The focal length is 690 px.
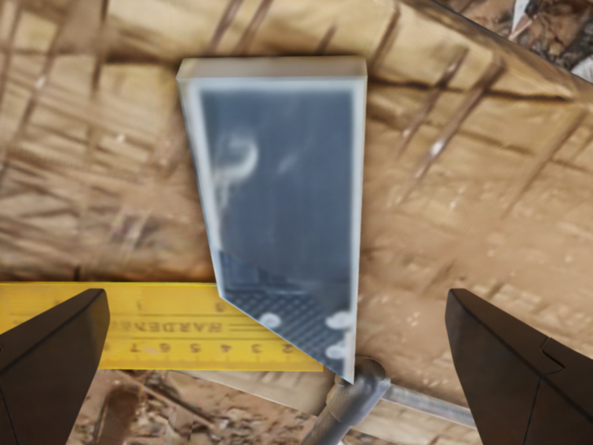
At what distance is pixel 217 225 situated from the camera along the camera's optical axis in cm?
19.3

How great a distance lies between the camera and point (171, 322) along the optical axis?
0.741 ft

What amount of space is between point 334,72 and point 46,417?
100mm

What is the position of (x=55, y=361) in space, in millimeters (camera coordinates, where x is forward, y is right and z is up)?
(145, -50, -29)

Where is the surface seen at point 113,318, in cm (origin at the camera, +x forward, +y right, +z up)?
(22.6, -6.0, -3.1)

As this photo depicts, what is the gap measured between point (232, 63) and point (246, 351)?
0.103 m

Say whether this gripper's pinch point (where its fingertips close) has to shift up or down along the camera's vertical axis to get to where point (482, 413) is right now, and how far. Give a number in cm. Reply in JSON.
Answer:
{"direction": "down", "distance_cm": 2.2}

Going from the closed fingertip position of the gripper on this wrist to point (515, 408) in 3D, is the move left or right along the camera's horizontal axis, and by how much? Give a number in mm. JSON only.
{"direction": "right", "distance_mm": 47}

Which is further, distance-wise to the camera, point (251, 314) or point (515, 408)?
point (251, 314)

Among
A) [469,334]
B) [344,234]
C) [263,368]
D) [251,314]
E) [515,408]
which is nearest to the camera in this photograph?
[515,408]

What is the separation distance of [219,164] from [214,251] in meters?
0.030

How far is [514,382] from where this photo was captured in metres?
0.133

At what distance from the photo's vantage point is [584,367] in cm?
12.5

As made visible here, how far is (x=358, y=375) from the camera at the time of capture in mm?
238

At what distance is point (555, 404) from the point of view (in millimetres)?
117

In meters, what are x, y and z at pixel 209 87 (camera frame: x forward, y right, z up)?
(0.167, -0.021, 0.033)

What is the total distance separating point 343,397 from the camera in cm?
24.3

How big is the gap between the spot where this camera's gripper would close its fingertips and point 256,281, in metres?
0.030

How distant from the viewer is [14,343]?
0.137 metres

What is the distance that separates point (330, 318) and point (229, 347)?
40 mm

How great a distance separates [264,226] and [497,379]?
78 mm

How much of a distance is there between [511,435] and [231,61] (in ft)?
0.353

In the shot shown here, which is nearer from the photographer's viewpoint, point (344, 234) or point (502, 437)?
point (502, 437)

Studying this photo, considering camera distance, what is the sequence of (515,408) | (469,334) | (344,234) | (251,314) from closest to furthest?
(515,408)
(469,334)
(344,234)
(251,314)

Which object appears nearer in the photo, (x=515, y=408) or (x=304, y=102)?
(x=515, y=408)

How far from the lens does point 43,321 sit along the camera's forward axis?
14.9cm

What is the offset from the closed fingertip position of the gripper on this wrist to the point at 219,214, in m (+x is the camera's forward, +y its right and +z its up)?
(0.014, -0.016, 0.022)
